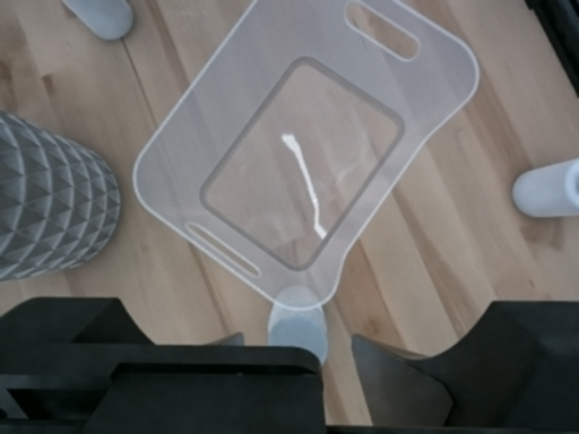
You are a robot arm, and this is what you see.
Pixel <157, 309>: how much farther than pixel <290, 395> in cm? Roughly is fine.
about 19 cm
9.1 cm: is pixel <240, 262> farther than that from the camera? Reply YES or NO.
YES
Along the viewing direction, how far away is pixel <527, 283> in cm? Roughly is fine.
about 22 cm
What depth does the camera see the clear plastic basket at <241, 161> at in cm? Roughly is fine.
about 23 cm
